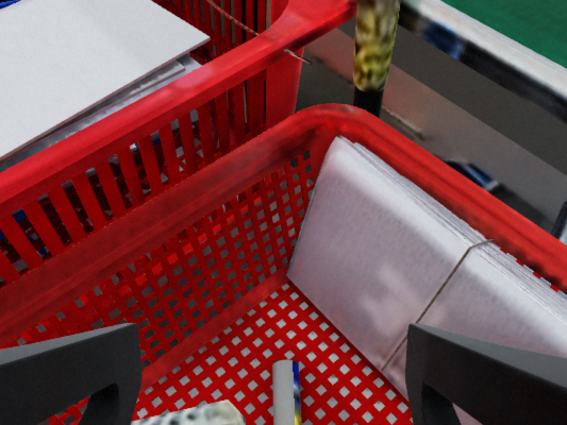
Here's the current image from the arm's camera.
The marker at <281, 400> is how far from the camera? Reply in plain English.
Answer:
Around 9.7 inches.
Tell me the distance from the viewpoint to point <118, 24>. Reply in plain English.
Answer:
Close to 9.3 inches.
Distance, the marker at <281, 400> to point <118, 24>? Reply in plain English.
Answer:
My estimate is 7.2 inches.
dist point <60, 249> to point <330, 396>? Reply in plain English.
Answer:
Somewhere around 5.7 inches.
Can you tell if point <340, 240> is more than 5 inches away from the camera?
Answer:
Yes
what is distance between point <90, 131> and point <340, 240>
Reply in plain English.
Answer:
5.1 inches
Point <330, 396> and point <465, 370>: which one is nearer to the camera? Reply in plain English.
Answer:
Point <465, 370> is in front.
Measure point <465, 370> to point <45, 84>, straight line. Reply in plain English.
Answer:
My estimate is 7.6 inches.
